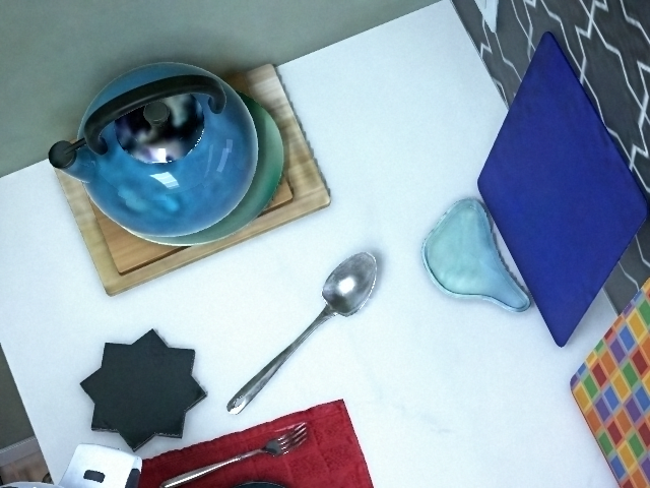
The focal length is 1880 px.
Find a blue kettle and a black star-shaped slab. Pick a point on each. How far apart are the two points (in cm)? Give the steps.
Blue kettle: at (228, 142), depth ≈ 207.3 cm
Black star-shaped slab: at (148, 405), depth ≈ 209.3 cm
Gap in the image plane ≈ 30.4 cm
Depth gap = 209.3 - 207.3 = 2.0 cm
Straight-line distance = sqrt(gap in the image plane^2 + depth gap^2) = sqrt(30.4^2 + 2.0^2) = 30.5 cm
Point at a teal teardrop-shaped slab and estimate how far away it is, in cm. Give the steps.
Position in the image: (450, 250)
Opposite edges: (435, 284), (497, 253)
Apparent span = sqrt((497 - 435)^2 + (284 - 253)^2) = 69 px
Physical span ≈ 8.0 cm
Distance from the camera = focal length * physical span / apparent span = 1880 * 8.0 / 69 = 218.0 cm
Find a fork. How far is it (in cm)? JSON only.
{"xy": [192, 475], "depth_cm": 205.9}
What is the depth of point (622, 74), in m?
1.76
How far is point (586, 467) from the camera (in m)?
2.05
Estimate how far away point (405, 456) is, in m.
2.07
